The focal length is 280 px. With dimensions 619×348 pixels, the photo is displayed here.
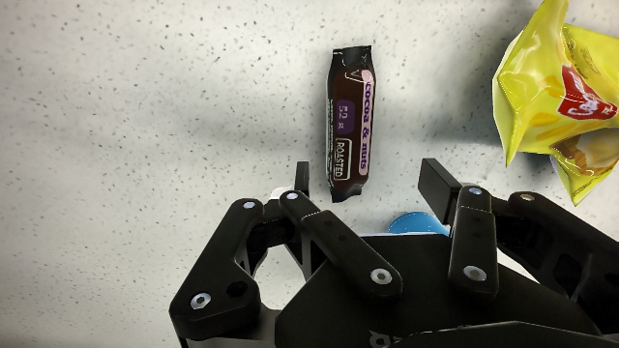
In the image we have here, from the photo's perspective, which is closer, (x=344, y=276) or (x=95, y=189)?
(x=344, y=276)

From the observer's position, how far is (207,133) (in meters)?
0.24

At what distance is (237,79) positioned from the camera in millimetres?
224

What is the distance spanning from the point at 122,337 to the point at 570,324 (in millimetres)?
466

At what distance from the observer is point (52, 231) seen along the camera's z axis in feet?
0.95

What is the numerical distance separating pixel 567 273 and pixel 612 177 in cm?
25.3

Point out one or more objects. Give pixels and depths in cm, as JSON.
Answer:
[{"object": "yellow packet", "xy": [531, 100], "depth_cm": 17.1}, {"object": "small candy bar", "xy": [342, 92], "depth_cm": 20.7}]

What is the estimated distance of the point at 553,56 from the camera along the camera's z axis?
0.17 meters

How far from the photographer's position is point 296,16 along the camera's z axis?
20.4cm

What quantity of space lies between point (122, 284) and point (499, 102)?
407mm

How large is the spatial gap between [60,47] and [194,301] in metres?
0.24

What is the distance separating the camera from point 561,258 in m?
0.10

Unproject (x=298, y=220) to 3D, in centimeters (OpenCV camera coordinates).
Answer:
(-0.4, 1.8, 10.8)

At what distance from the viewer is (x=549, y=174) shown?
26.4 centimetres

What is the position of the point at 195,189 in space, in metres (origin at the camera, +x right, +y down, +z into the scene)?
(-0.109, 0.015, 0.269)

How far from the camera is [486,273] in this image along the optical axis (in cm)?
7.6

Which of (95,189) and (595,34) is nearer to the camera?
(595,34)

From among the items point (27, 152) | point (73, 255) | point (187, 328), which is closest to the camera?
point (187, 328)
